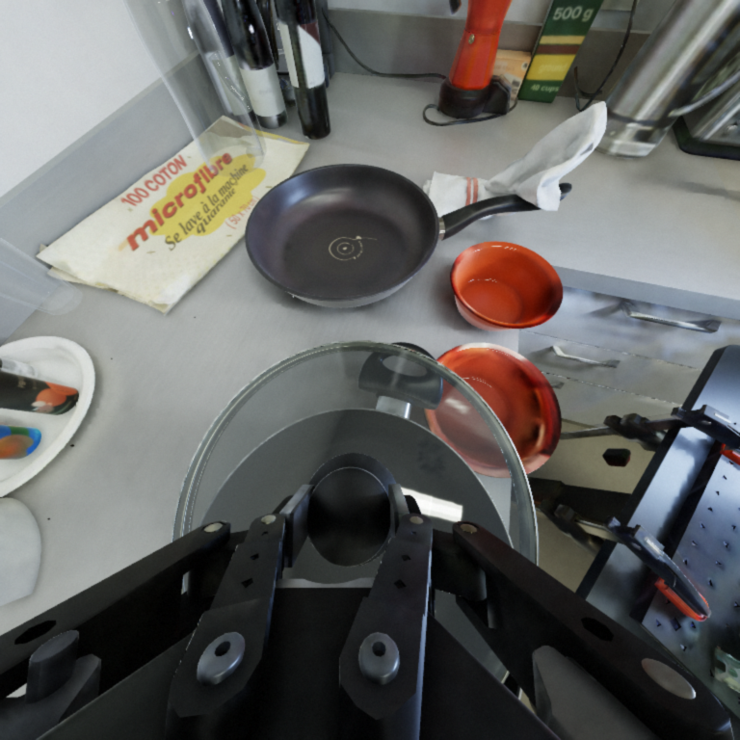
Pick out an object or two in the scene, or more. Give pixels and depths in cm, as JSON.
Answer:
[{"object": "printed cloth", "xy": [174, 245], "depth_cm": 42.2}, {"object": "green coffee package", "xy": [560, 47], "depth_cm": 52.9}, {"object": "white towel", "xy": [556, 152], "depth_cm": 30.5}, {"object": "dark frying pan", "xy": [341, 218], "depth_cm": 44.1}]

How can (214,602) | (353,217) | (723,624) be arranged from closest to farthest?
(214,602) < (723,624) < (353,217)

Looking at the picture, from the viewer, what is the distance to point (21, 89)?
0.330 meters

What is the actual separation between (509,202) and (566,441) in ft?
4.309

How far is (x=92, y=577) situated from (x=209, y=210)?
0.594m

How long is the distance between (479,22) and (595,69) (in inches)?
14.33

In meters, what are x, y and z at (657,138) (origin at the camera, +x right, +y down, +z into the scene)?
(0.623, -0.502, 0.486)

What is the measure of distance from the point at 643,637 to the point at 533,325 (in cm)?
36.0

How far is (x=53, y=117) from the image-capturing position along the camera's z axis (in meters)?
0.361

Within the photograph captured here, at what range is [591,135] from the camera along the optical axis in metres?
0.261

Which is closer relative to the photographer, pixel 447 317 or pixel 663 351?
pixel 447 317

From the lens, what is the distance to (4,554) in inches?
9.21

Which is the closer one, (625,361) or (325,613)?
(325,613)

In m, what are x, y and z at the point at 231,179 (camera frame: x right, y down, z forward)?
(-0.304, -0.419, 0.494)

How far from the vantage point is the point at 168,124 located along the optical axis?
0.491 meters

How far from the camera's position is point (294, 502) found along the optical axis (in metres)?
0.107

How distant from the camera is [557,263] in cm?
40.4

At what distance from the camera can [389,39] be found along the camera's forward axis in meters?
0.613
